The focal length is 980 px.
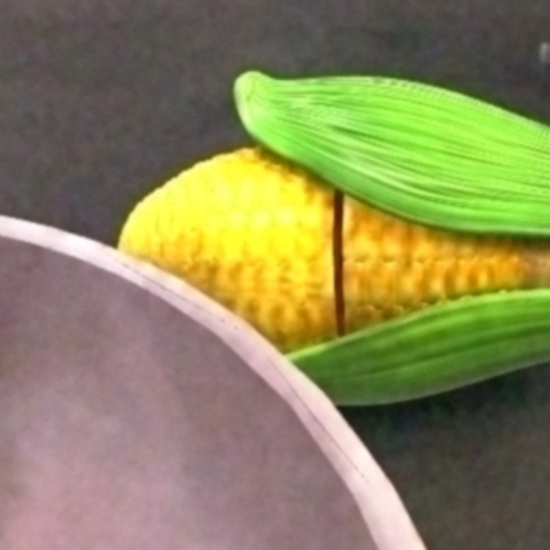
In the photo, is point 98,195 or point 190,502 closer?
point 190,502

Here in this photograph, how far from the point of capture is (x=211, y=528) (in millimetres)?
99

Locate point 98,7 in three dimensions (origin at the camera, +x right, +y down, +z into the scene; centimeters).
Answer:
(-5.4, -8.1, 30.3)

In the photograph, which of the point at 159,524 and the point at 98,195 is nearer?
the point at 159,524

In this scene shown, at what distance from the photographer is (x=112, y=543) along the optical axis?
0.358 feet

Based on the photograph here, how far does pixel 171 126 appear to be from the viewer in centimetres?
23.9

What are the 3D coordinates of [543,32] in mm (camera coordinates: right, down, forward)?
(76, -68, 285)

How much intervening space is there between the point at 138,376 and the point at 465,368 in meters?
0.058

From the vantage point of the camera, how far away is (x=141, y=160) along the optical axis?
22.5 cm

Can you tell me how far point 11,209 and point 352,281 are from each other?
0.320 feet

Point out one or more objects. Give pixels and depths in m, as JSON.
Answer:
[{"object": "toy corn", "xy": [502, 152], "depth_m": 0.138}]

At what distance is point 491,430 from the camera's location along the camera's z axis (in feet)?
0.506

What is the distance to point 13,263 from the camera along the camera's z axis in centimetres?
10.1

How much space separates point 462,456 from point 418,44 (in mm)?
159

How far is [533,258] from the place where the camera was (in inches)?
5.50

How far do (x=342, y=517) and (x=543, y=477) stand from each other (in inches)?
3.17

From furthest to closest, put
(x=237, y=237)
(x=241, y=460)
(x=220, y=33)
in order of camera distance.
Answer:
(x=220, y=33)
(x=237, y=237)
(x=241, y=460)

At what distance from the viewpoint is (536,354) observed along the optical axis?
143 mm
